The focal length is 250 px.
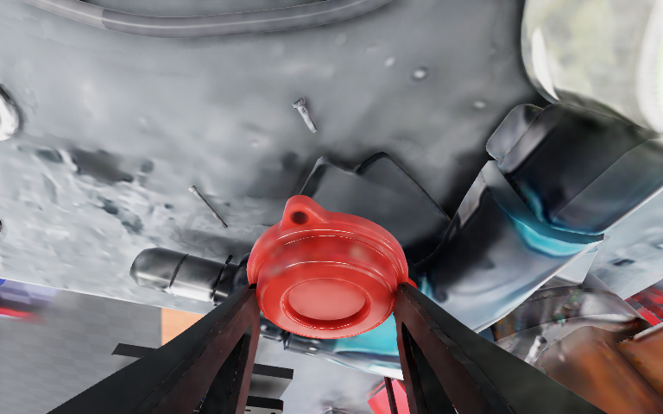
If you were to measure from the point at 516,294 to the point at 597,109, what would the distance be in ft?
0.287

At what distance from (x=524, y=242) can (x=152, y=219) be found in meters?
0.220

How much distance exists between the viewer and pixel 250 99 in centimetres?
13.0

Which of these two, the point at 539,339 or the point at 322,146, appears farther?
the point at 539,339

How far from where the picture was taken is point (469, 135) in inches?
5.63

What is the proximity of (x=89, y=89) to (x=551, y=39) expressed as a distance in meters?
0.211

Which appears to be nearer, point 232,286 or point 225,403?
point 225,403

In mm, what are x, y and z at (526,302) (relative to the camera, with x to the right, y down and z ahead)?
(158, 77, 201)

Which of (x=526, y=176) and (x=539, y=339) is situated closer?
(x=526, y=176)

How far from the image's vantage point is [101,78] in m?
0.123

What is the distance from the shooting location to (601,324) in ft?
0.584

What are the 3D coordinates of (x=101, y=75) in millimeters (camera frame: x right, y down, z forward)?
(-114, -65, 122)

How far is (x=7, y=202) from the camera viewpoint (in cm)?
16.4

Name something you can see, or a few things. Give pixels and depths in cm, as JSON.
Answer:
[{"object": "red round cap", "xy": [302, 285], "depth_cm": 8.5}, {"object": "grey cable", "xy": [191, 25], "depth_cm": 10.5}, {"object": "screw", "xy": [299, 103], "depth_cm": 12.5}]

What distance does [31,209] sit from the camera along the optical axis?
0.550 feet

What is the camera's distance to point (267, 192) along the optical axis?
16.3 cm

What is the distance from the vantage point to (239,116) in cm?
13.5

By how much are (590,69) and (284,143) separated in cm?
13.2
